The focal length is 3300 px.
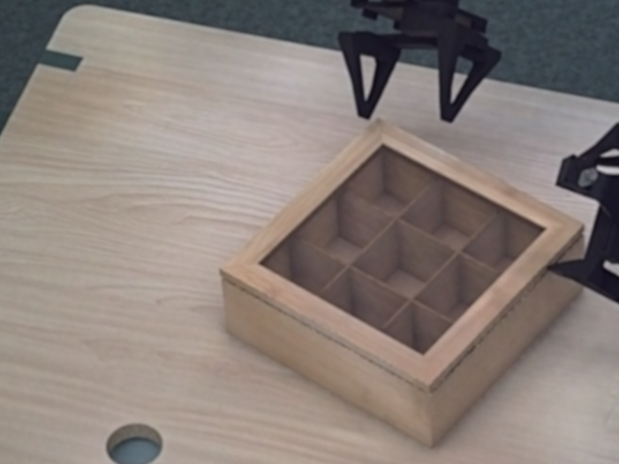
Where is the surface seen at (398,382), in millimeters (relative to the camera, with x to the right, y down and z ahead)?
(77, 130, 2845)

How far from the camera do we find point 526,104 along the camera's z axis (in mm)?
3163

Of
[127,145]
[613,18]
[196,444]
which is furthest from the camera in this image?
[613,18]

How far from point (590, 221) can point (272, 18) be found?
46.74 inches

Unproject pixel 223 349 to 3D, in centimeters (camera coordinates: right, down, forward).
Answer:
(-7.7, 10.6, 297.0)

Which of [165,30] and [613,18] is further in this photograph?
[613,18]

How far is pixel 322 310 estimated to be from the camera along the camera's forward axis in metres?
2.878

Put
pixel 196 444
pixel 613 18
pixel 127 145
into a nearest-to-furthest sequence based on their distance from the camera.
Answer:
pixel 196 444 < pixel 127 145 < pixel 613 18

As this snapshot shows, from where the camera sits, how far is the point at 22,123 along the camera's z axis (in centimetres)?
317.7

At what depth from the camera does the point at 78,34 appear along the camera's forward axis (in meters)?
3.258

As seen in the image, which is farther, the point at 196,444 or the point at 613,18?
the point at 613,18

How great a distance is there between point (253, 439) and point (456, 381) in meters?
0.188

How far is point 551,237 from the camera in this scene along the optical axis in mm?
2925

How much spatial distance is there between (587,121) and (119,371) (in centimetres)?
52.6

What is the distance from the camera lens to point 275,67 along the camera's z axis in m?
3.214

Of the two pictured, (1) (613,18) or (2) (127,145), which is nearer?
(2) (127,145)

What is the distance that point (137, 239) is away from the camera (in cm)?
306.7

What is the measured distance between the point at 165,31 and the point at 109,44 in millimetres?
57

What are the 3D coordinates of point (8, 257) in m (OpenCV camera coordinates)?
(-0.279, 0.023, 3.060)

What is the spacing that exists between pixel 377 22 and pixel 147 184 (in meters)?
1.092

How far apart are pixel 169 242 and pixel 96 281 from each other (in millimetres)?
80

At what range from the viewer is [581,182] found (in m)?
2.722

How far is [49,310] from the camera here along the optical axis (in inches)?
118.58
